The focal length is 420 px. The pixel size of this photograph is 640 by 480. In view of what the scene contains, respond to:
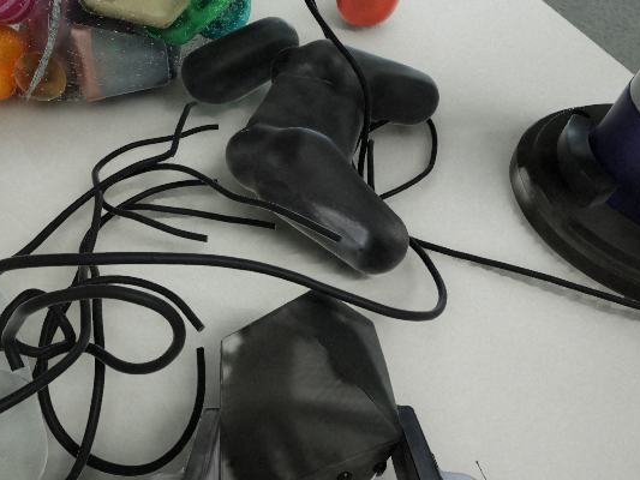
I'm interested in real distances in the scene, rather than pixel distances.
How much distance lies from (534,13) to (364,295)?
36.3 cm

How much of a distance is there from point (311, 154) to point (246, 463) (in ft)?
0.42

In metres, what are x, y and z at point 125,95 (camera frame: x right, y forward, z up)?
(-0.147, 0.310, 0.109)

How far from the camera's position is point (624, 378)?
7.68 inches

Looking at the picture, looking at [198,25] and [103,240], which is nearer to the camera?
[103,240]

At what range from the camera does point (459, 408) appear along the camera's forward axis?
7.20 inches

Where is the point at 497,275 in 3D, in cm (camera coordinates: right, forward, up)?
(9.3, 22.6, -1.9)

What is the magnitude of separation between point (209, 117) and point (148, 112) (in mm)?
45

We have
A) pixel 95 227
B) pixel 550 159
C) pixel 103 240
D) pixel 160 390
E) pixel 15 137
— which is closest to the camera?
pixel 160 390

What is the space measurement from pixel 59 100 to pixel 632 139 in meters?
0.35

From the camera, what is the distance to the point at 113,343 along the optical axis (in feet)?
0.63

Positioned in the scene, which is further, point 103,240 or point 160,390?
point 103,240

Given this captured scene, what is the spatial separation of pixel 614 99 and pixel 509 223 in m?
0.17

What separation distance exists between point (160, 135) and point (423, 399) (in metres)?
0.23

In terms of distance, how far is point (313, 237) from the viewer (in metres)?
0.21

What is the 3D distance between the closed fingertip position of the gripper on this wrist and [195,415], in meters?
0.05

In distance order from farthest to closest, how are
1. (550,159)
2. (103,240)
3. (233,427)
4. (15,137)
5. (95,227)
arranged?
1. (15,137)
2. (550,159)
3. (103,240)
4. (95,227)
5. (233,427)

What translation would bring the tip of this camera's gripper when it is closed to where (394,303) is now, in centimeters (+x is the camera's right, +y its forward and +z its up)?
(4.2, 5.9, 3.4)

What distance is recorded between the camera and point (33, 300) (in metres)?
0.10

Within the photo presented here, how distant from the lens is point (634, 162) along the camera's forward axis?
0.22m

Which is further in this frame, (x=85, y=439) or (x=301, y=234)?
(x=301, y=234)

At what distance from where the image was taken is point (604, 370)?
7.76 inches

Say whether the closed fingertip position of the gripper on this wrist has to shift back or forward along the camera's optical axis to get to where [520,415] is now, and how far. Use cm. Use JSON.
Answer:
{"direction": "forward", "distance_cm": 2.9}

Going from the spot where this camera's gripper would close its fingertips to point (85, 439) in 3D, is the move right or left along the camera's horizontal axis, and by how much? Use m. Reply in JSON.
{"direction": "left", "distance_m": 0.077}

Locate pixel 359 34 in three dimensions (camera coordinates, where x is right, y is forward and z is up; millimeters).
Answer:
(35, 378, 184)

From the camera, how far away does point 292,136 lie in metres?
0.20

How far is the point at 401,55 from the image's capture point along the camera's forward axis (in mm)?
358
